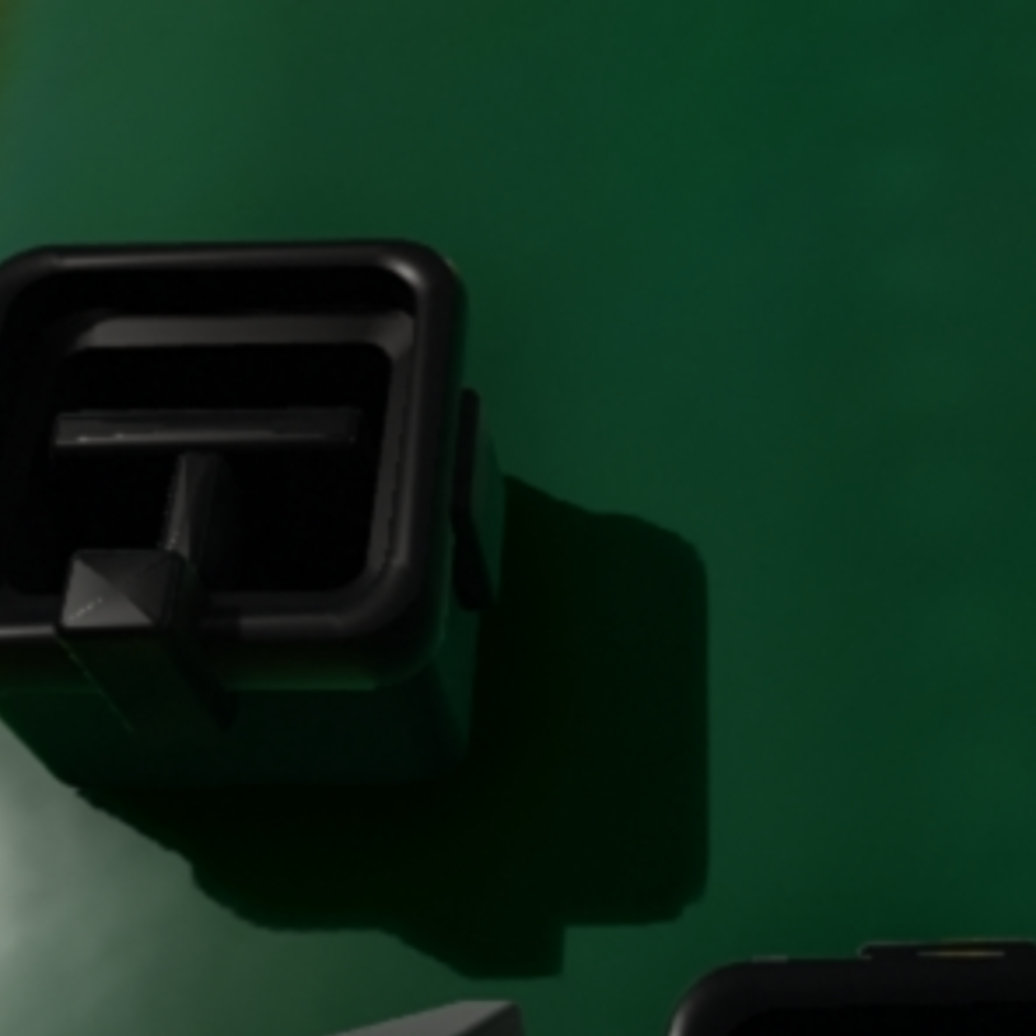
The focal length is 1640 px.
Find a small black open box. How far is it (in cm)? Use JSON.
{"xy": [82, 533], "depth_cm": 10.5}
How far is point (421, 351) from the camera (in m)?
0.098
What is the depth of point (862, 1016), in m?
0.078
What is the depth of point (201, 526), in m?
0.094
